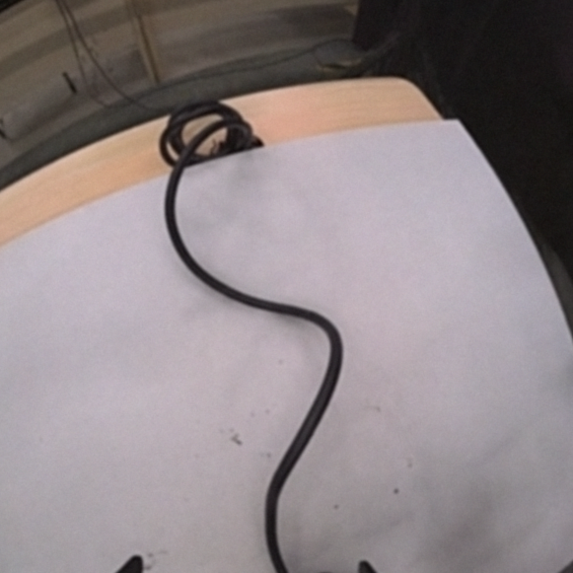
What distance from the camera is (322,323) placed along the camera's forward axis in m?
0.206

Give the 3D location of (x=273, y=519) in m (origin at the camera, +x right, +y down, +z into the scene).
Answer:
(-0.006, 0.132, 0.162)

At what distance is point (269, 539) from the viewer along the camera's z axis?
0.165 metres

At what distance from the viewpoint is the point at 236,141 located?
28.5cm

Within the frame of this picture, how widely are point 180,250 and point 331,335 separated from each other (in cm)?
11.6

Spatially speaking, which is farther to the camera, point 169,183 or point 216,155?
point 216,155

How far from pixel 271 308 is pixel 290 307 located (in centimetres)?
1.4

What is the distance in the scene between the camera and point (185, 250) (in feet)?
0.741

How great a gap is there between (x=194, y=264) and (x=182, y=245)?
0.016 meters

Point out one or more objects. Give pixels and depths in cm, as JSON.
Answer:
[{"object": "black power cord", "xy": [173, 188], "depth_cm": 20.7}]

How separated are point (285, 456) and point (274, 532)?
0.065 meters

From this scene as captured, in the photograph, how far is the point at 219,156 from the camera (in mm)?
295

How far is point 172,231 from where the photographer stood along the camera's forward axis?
217mm

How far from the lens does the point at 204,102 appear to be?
0.260 metres

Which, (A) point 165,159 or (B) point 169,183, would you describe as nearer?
(B) point 169,183

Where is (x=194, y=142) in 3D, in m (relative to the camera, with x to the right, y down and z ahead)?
(-0.059, -0.097, 0.207)

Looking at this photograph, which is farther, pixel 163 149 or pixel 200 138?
pixel 163 149

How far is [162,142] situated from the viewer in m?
0.249
